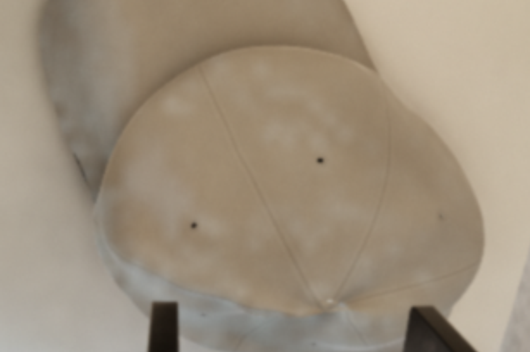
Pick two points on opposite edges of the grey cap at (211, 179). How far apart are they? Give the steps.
Actual size ≈ 16.0 cm
Endpoints: (100, 257), (374, 66)
Size in pixels = √((374 - 100)² + (257 - 66)²) = 334 px
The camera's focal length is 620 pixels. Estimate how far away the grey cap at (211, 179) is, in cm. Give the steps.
Depth = focal length · actual size / size in pixels = 620 · 16.0 / 334 = 29.7 cm
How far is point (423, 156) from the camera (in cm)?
26.3
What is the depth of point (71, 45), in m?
0.30
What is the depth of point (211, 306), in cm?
26.5
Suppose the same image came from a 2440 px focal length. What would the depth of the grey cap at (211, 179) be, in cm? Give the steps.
Depth = focal length · actual size / size in pixels = 2440 · 16.0 / 334 = 116.9 cm
